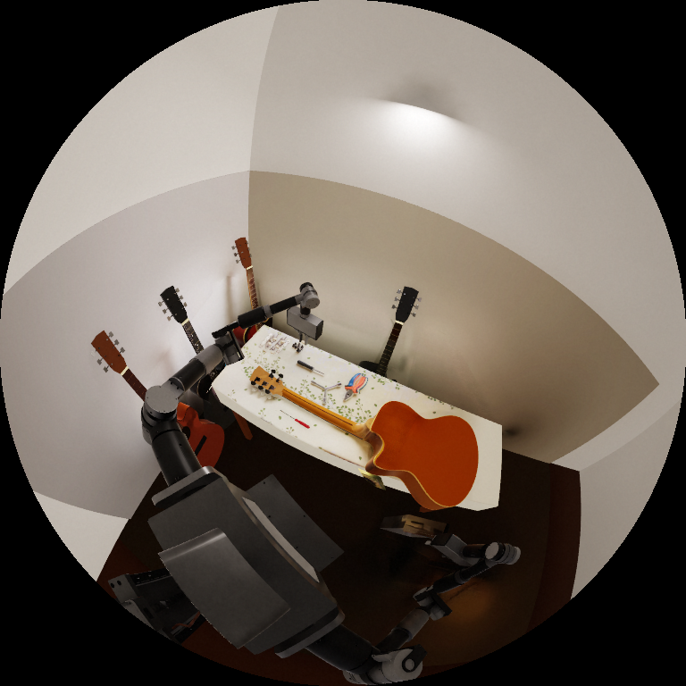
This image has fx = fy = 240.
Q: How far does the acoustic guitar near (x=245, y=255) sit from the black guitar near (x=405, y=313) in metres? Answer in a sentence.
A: Measured in 3D, the distance from the black guitar near (x=405, y=313) to the acoustic guitar near (x=245, y=255) is 0.909 m.
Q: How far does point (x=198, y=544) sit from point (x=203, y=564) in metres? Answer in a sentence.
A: Measured in 3D, the distance from point (x=203, y=564) to point (x=198, y=544) is 0.020 m.
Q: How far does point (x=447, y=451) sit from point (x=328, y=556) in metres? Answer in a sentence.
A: Measured in 3D, the distance from point (x=328, y=556) to point (x=447, y=451) is 0.693 m.
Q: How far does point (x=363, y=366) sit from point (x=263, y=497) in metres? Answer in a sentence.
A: Measured in 3D, the distance from point (x=263, y=497) to point (x=363, y=366) is 0.874 m.
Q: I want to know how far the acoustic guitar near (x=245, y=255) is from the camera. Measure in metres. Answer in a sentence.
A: From the viewpoint of this photo, the acoustic guitar near (x=245, y=255) is 1.171 m away.
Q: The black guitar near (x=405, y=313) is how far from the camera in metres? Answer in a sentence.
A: The depth at the black guitar near (x=405, y=313) is 1.110 m.
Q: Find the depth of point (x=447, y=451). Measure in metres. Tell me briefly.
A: Measured from the camera, point (x=447, y=451) is 0.769 m away.
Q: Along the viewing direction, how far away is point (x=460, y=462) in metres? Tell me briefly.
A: The z-distance from the camera to point (x=460, y=462) is 0.744 m.
